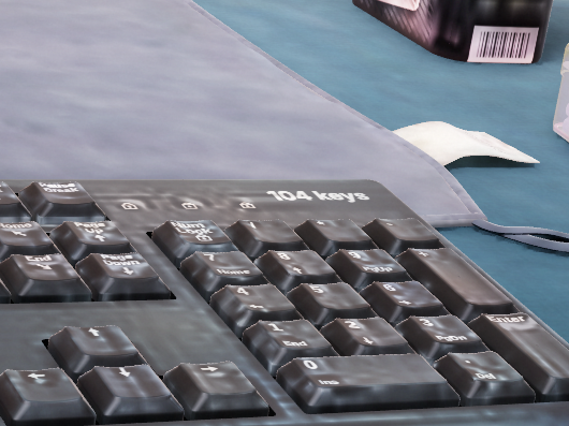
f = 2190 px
**Question:** Depth to the spot at (219,144), please. Measure in centimeters.
**Answer:** 66.9

**Question:** camera to the spot at (68,121) distance pls
Measure in centimeters.
**Answer:** 66.9

**Question:** In this picture, how far from the camera is the spot at (457,349)? Measure in centimeters.
**Answer:** 49.4

**Question:** Tell me the distance from the viewpoint to the spot at (337,59). Measure in centimeters.
**Answer:** 79.7

**Question:** how far the spot at (297,232) from the spot at (337,59)
Measure in centimeters.
**Answer:** 25.5

**Question:** Could you check which is nearer to the camera, the spot at (110,231) or the spot at (370,112)?
**Answer:** spot at (110,231)

**Question:** What is the true 3D distance from the spot at (457,349) to the spot at (370,112)? Measure in centimeters.
**Answer:** 25.2

